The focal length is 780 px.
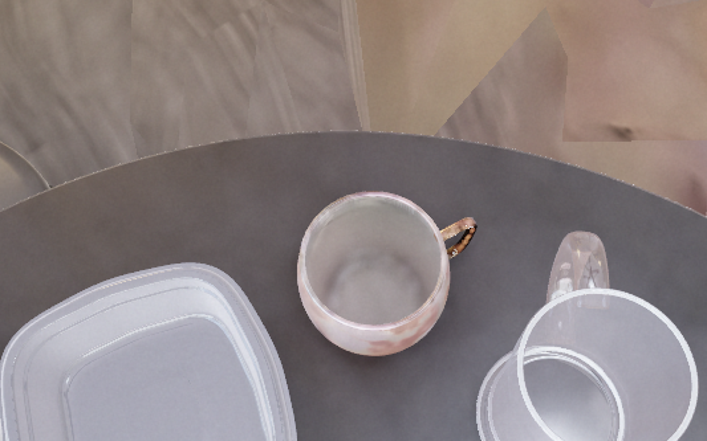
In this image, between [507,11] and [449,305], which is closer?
[449,305]

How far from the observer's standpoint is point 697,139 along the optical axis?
143.6 centimetres

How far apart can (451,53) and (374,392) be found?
109.6cm

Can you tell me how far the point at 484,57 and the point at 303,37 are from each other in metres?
0.355

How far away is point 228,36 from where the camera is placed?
154.8 centimetres

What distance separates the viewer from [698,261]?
561 mm

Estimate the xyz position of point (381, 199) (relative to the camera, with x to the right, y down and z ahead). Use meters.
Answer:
(0.017, -0.013, 0.490)

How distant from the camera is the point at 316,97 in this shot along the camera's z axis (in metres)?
1.490

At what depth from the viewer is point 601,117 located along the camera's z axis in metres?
1.458

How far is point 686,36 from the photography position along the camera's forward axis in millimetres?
1522

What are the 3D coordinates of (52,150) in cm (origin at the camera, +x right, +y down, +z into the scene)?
(-56.7, -13.2, 145.9)

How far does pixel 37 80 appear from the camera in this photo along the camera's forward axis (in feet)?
4.986

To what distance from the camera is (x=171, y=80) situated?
4.962 ft

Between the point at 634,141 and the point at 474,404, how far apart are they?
1042mm

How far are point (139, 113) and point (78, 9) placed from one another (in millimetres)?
286

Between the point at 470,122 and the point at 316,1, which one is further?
the point at 316,1

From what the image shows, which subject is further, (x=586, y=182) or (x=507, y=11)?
(x=507, y=11)

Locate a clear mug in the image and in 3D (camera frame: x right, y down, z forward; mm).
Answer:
(564, 371), at (138, 99, 514)
